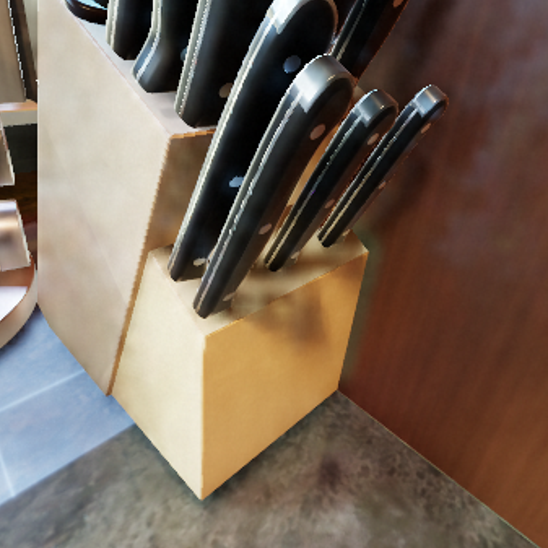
Say how far the steak knife @ (314, 195) is from the point at (379, 522).
=> 17.4 centimeters.
depth from camera for the steak knife @ (314, 195)
=> 16.0 centimeters.
I'd like the distance from the camera to the point at (526, 187).
=> 16.5 centimeters.
What's the camera depth reading for the point at (139, 51)?
=> 14.7 centimeters.
What's the depth of the point at (543, 30) in this frame?
=> 14.2 centimeters.
Is it the point at (52, 28) or the point at (251, 532) that's closer to the camera?
=> The point at (52, 28).
Is the point at (451, 82) nearer to the point the photo was taken from than the point at (379, 522)?
=> Yes.
